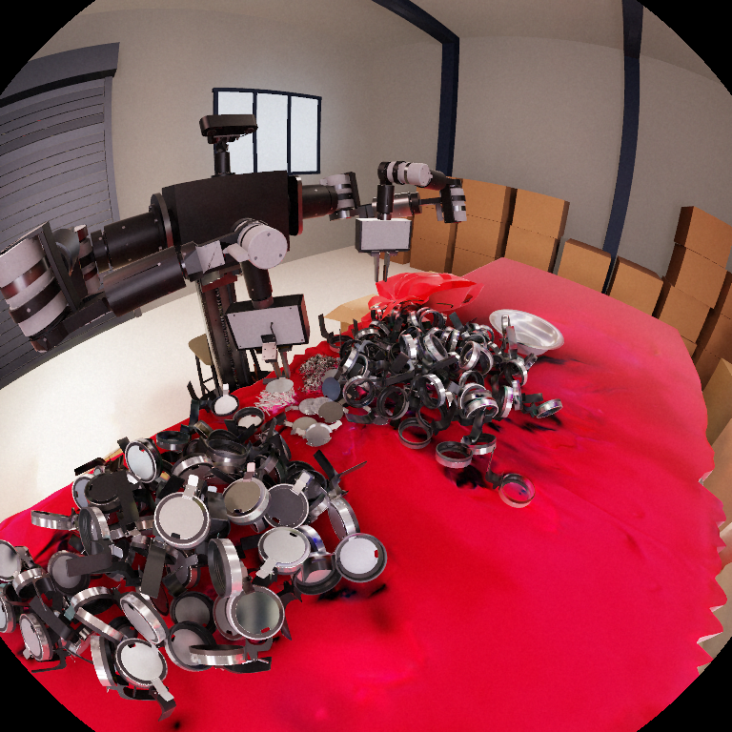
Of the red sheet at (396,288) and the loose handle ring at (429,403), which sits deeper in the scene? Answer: Farther: the red sheet
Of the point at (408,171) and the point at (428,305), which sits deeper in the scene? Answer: Farther: the point at (428,305)
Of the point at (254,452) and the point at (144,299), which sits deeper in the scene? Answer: Farther: the point at (254,452)
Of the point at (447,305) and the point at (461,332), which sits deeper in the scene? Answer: Farther: the point at (447,305)
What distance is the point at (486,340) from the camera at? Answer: 79 centimeters or so.
